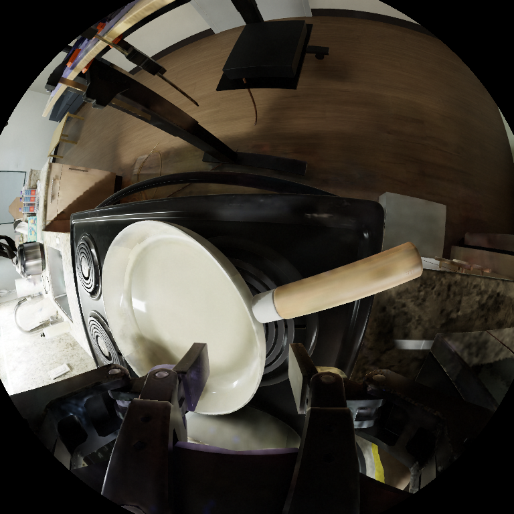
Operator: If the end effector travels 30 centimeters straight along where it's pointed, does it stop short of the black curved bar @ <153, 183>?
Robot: no
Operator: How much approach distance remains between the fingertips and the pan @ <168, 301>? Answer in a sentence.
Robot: The pan @ <168, 301> lies ahead of the gripper tips, along the gripper axis, by 6.3 inches.
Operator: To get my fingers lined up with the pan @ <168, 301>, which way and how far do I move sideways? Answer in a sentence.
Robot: The lateral move that lines the hand up with the pan @ <168, 301> is 4.9 inches left.
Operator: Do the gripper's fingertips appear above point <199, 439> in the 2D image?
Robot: Yes.
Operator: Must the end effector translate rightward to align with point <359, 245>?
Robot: yes
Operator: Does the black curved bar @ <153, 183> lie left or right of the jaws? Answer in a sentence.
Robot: The lateral correction needed for the black curved bar @ <153, 183> is to the left.
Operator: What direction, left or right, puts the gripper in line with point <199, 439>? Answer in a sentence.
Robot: From the hand's current position, point <199, 439> is to the left.
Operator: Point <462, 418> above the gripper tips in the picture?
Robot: No.
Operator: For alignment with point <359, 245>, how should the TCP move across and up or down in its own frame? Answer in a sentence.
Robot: Aligning the claw with point <359, 245> in the gripper's frame takes 4.5 inches right and 3.0 inches up.
